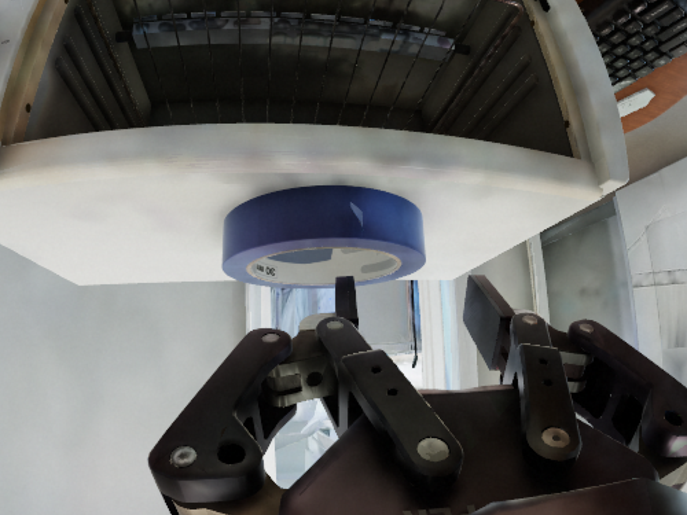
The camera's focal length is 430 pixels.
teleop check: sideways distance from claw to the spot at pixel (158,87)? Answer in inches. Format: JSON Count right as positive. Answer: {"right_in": -7.3}
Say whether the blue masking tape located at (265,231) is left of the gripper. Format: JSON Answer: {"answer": true}
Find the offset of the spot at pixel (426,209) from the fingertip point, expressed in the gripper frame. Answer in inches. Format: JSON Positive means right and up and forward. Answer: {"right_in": 0.7, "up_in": 0.8, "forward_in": 2.2}
